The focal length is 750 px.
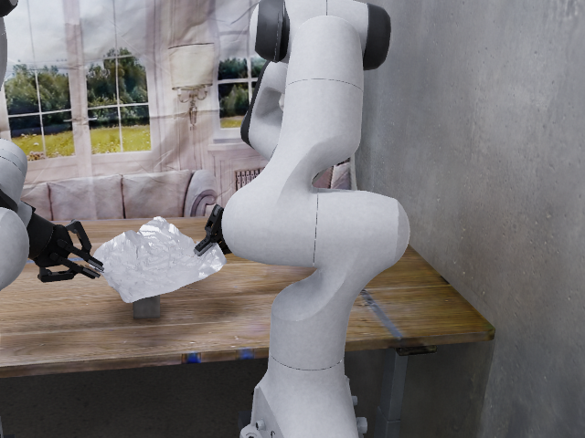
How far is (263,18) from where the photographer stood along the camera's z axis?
3.614 feet

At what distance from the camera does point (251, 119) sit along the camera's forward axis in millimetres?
1498

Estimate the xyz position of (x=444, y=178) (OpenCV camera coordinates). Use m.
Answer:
(0.358, -0.096, 1.758)

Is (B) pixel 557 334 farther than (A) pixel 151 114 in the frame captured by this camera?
No

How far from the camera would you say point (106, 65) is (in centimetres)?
185.1

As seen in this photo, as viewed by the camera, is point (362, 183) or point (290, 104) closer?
point (290, 104)

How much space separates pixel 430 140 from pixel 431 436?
73.4 centimetres

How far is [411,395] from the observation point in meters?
1.966

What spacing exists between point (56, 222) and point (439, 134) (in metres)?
1.014

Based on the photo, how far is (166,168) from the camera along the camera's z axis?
203.2 cm

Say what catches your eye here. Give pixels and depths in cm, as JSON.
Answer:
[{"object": "aluminum foil", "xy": [122, 262], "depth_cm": 149.2}]

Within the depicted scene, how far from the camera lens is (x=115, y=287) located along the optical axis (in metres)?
1.335

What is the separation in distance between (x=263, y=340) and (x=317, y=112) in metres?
0.585

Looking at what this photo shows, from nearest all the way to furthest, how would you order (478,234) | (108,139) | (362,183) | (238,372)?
(478,234), (108,139), (362,183), (238,372)

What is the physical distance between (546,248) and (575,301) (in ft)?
0.400

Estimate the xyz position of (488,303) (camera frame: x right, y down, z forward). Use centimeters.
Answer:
(41.1, 17.7, 156.7)

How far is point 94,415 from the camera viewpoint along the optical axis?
257.7cm

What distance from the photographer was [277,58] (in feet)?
3.636
